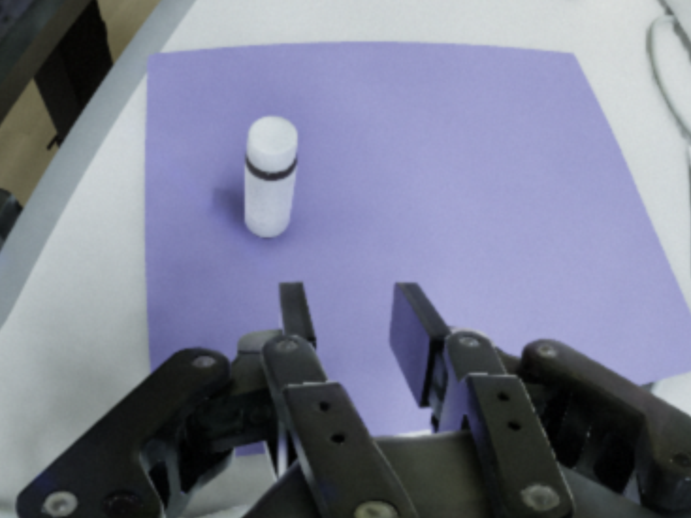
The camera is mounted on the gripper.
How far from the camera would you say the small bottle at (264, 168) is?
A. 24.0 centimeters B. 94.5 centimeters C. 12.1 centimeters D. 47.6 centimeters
A
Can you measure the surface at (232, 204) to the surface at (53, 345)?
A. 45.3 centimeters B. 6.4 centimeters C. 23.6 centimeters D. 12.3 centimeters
D
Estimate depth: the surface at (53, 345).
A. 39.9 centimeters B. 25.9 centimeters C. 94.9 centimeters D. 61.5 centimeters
B
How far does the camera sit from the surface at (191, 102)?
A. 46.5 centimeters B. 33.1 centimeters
B
